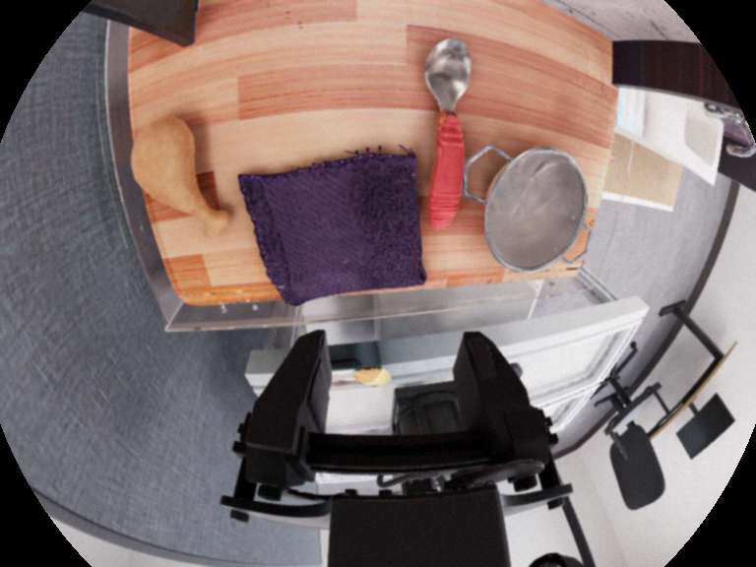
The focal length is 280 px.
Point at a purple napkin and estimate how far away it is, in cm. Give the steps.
Location: (312, 232)
Edge pixels: (255, 239), (419, 212)
Size in the image = sqrt((419 - 255)^2 + (239 - 212)^2) = 166 px
True size ≈ 11.1 cm
Depth = focal length * true size / size in the image = 280 * 11.1 / 166 = 18.7 cm
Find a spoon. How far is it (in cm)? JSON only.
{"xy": [450, 76], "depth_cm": 13.7}
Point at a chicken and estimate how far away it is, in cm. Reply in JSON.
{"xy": [174, 184], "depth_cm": 12.5}
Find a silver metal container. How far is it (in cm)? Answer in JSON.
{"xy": [554, 195], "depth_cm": 18.5}
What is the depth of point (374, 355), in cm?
30.4
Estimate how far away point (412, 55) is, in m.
0.129
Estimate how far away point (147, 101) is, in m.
0.112
